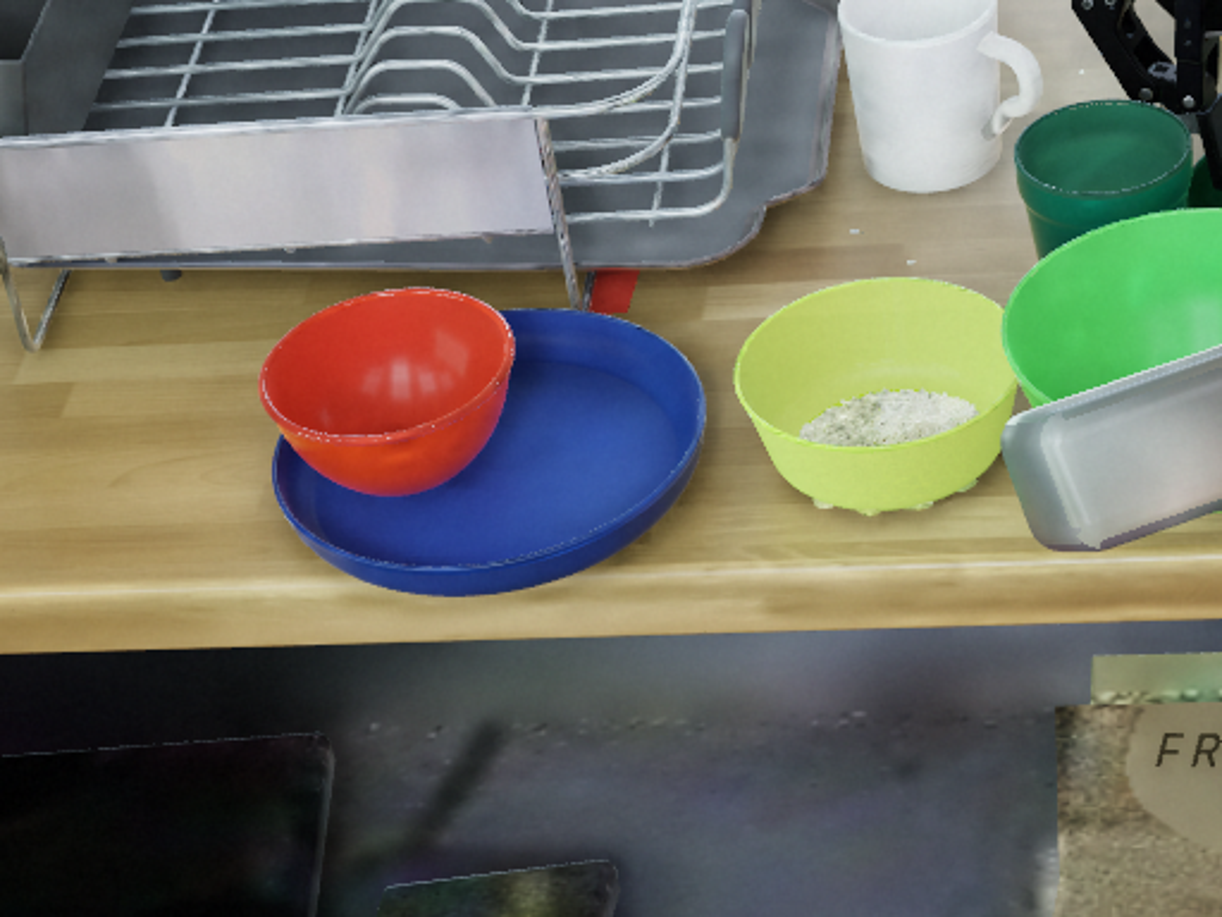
[request] How far into the scene is the red bowl at column 366, row 380, counting from the camera?
[reply] 1.55 m
[request] Set the gripper width for the red bowl at column 366, row 380: how wide is it?
[reply] 0.10 m
[request] Tell me the distance between the camera and the dark green cup at column 1108, row 144.
[reply] 1.55 m
